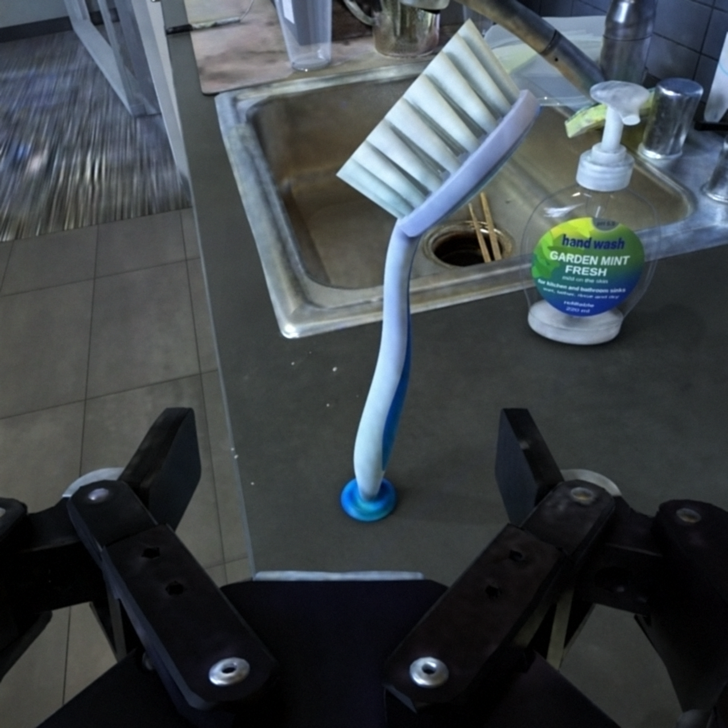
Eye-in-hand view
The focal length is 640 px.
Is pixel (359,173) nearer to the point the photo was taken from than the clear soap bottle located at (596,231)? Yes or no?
Yes.
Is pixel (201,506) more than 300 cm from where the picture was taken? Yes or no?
No.
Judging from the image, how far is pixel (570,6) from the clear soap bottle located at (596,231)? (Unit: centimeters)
75.6
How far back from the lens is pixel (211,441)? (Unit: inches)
61.4
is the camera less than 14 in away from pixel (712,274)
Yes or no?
No.
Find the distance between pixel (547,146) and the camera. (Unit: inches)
32.5
